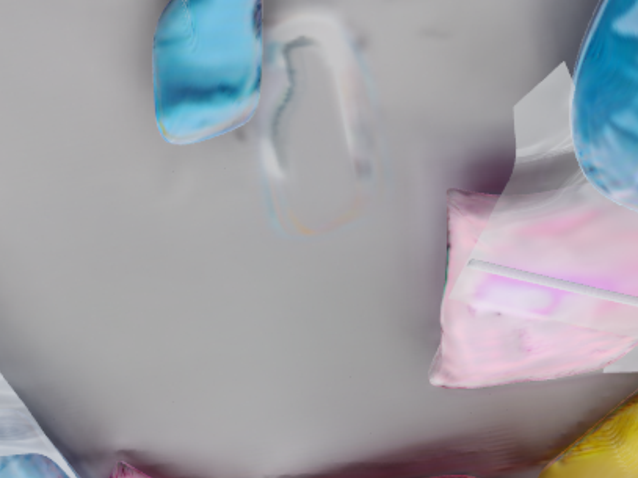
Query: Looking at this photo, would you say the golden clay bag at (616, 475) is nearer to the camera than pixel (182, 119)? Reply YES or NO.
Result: NO
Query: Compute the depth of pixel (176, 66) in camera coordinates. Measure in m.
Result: Roughly 0.204 m.
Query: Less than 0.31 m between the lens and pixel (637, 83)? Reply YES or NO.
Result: YES
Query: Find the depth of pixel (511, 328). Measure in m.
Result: 0.256 m or so.
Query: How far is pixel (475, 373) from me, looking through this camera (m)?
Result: It's 0.269 m away.
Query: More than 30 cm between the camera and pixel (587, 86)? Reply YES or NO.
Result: NO
